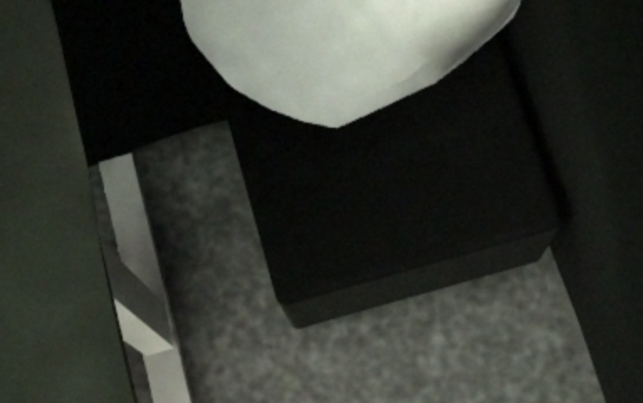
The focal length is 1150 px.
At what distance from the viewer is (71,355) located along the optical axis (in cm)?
114.8

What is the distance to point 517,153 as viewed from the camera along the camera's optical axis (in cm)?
172.5

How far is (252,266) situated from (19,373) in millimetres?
862

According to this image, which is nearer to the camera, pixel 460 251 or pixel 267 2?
pixel 267 2

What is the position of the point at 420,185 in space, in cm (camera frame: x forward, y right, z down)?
(172.1, 14.8, -2.4)

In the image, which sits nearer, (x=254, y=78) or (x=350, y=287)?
(x=254, y=78)

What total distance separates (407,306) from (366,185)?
1.020 feet

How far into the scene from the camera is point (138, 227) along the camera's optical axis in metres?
1.986

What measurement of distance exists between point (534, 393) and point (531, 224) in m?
0.349

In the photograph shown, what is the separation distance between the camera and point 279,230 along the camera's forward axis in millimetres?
1716

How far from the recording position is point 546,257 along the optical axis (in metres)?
1.959

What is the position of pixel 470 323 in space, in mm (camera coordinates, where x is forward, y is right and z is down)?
(1936, 251, 204)

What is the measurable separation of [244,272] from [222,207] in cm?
12.5

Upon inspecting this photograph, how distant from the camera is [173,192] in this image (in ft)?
6.664

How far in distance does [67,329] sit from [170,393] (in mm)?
771

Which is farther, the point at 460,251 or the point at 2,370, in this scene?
the point at 460,251

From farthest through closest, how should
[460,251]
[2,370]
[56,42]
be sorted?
[460,251] → [56,42] → [2,370]

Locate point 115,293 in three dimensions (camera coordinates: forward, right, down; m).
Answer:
(1.521, -0.275, 0.122)

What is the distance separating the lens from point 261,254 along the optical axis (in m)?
1.990

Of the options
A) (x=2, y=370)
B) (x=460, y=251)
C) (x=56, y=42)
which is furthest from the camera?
(x=460, y=251)

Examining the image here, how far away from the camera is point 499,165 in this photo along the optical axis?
5.651 ft

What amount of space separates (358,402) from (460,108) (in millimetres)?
523

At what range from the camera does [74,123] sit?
1.217 meters
